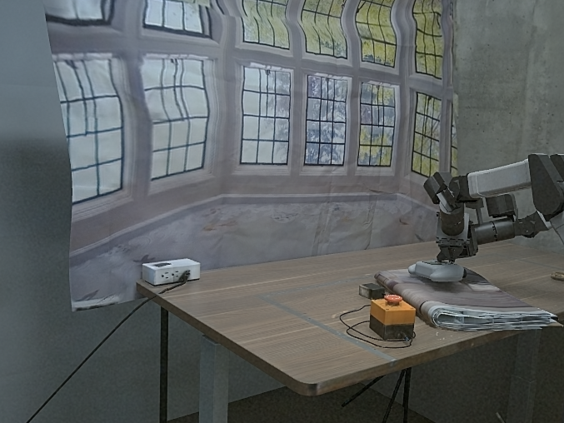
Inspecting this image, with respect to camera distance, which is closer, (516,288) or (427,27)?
(516,288)

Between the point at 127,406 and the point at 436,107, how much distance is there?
1700mm

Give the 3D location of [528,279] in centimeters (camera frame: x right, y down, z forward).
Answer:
(74.0, 20.4, 184.5)

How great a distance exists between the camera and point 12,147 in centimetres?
206.8

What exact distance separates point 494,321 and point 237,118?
0.86 metres

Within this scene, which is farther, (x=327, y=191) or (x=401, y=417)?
(x=401, y=417)

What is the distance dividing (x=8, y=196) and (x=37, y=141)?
0.21 m

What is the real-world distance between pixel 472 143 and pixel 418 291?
45.84 inches

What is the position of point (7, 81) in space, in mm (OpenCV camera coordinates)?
(-908, -432, 2028)

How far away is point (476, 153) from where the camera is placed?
8.162 feet

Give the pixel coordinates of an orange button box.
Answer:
[390, 320]

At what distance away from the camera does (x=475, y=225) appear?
162.6cm

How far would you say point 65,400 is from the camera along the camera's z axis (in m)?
2.32

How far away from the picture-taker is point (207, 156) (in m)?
1.69

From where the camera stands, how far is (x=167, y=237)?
167.3 cm

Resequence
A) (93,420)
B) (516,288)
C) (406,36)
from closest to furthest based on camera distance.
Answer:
(516,288) → (406,36) → (93,420)

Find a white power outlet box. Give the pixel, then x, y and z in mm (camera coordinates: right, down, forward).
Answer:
(174, 269), at (-284, 153, 1612)

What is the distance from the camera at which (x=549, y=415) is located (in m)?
2.29

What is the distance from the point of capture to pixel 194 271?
1.65 meters
